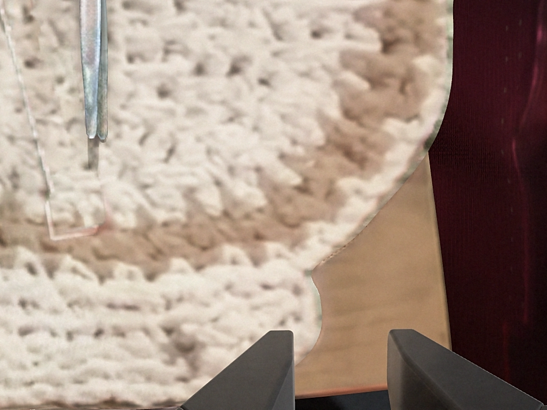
* **the surface at <429, 116> camera range (centimeters):** 21.0
* **the silver tweezers at pixel <94, 107>–the surface at <429, 116> distance (centimeters):** 10.6
* **the silver tweezers at pixel <94, 107> observed depth (centimeters):** 20.1
